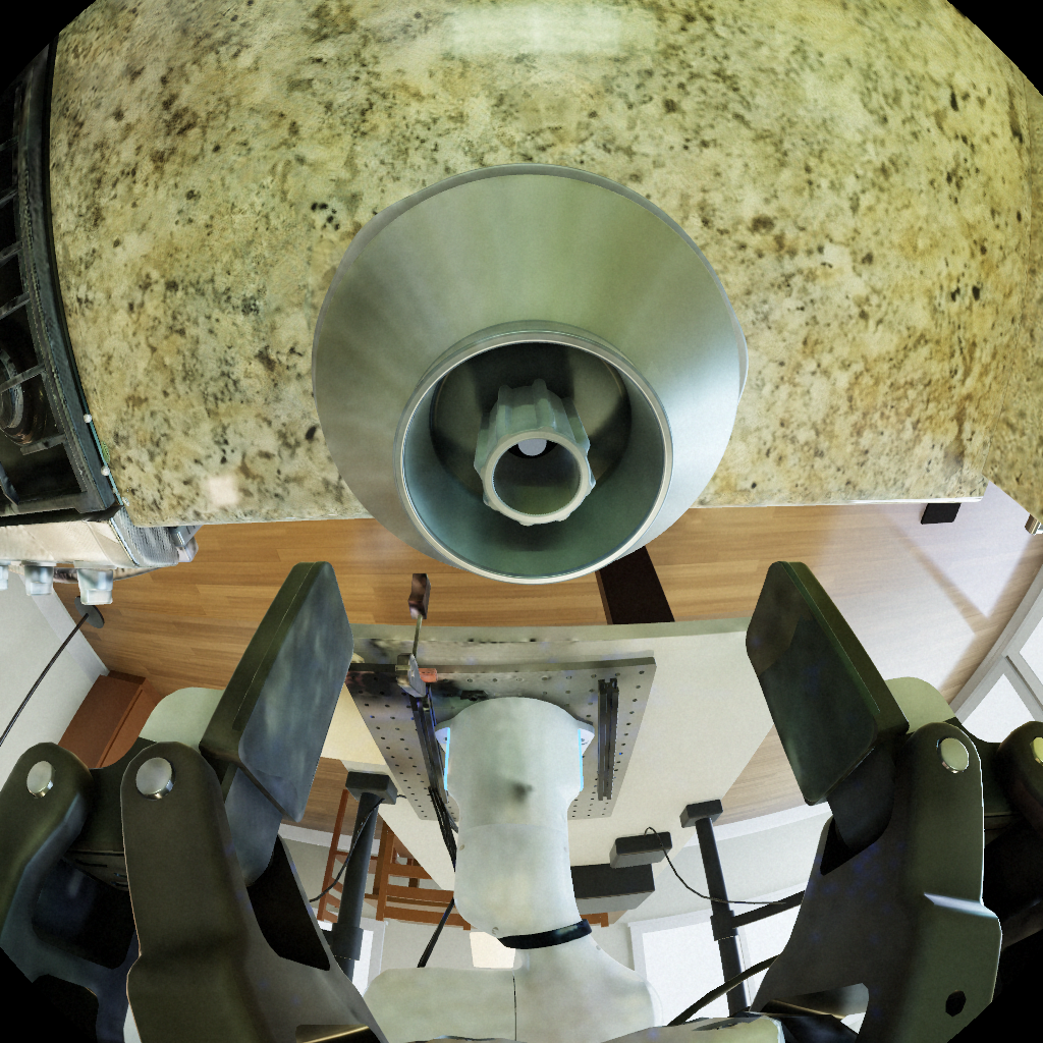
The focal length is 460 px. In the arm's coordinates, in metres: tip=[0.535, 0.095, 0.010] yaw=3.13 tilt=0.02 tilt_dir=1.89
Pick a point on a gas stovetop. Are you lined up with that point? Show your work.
Gas stovetop: at (87, 455)
Where the gripper would land: (543, 475)
Error right in the picture ≈ -0.341 m
Error up in the picture ≈ -0.036 m (measured parallel to the ground, though from here the point appears above the landing spot)
Picture right, in the arm's axes = (cos(yaw), sin(yaw)) = (cos(3.13), sin(3.13)) = (-1.000, 0.012)
Picture up, in the arm's axes = (-sin(yaw), cos(yaw)) = (-0.012, -1.000)
Move = error right × picture right + error up × picture up = -0.341 × (-1.000, 0.012) + (-0.036) × (-0.012, -1.000) = (0.341, 0.032) m
Goal = tip + move = (0.535, 0.095) + (0.341, 0.032) = (0.876, 0.127) m
Distance to move = √(0.341² + 0.032²) = 0.342 m
Lined up (within 0.02 m)? 0.342 ≥ 0.02, so no
